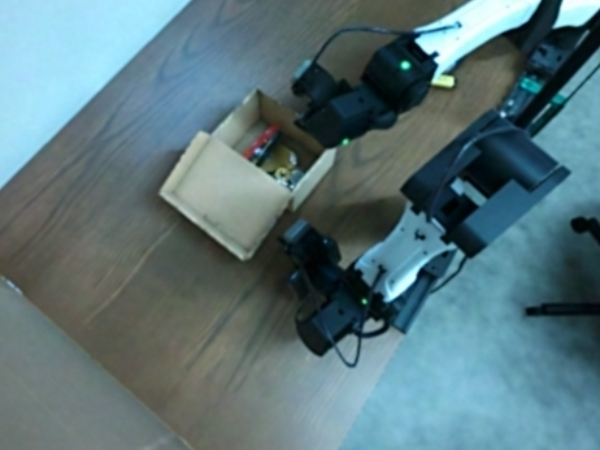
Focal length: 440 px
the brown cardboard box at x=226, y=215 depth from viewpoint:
0.78 m.
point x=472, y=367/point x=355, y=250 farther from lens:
Point x=472, y=367.
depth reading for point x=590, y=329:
1.56 m.
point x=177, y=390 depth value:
0.74 m.
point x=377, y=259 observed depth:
0.55 m.
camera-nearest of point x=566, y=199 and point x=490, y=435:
Point x=490, y=435.
